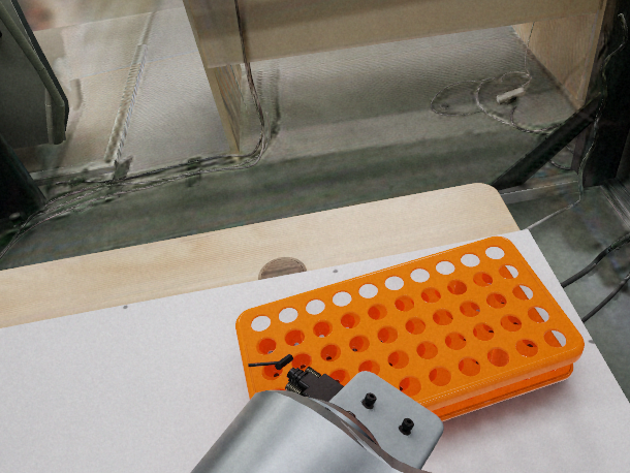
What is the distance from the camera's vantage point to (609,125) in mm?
1353

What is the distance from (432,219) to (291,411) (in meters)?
0.465

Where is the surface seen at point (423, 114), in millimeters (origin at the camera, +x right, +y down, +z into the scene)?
(384, -431, 1911)

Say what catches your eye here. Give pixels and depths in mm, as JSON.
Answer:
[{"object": "orange plastic tube rack", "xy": [412, 336], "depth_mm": 406}]

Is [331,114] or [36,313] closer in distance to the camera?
[36,313]

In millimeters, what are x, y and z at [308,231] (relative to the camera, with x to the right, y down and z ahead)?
(-7, -5, 599)

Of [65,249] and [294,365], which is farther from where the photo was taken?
[65,249]

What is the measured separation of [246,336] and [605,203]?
136.3 cm

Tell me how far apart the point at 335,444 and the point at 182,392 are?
1.135 feet

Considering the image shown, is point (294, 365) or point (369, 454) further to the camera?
point (294, 365)

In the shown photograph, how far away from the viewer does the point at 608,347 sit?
1170 millimetres

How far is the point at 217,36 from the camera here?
4.945 ft

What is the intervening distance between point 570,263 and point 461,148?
0.556 m

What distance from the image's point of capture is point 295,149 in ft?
6.110

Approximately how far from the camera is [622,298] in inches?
49.29

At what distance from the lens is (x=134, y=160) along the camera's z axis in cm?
194.4

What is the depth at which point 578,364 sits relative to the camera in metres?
0.428

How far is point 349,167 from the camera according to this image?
174.8 centimetres
